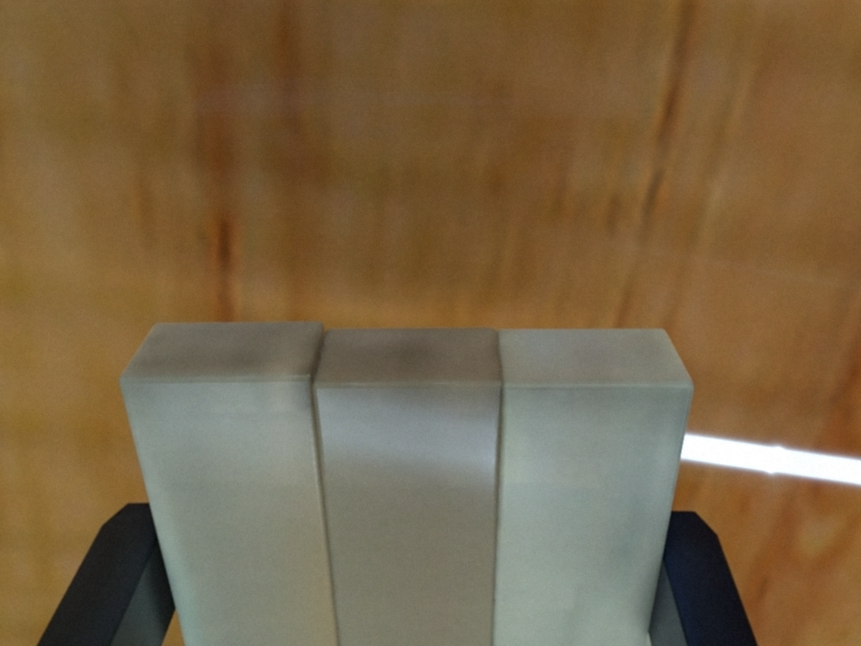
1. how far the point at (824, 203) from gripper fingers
roughly 11.8 cm
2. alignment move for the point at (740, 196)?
7.0 cm to the right, 3.4 cm up
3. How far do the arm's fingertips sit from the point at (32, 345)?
roughly 11.8 cm
